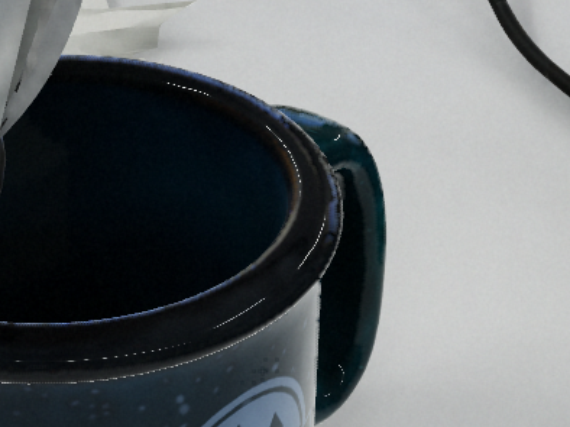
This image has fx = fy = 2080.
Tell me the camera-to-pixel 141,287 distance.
43.8 centimeters
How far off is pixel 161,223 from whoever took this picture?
42.7 centimeters
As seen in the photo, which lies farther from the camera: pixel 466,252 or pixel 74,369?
pixel 466,252
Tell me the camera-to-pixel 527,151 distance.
57.5 centimeters
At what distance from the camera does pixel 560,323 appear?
50.6 centimeters
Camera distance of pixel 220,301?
34.7 centimeters
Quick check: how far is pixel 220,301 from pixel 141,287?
9.3 centimeters
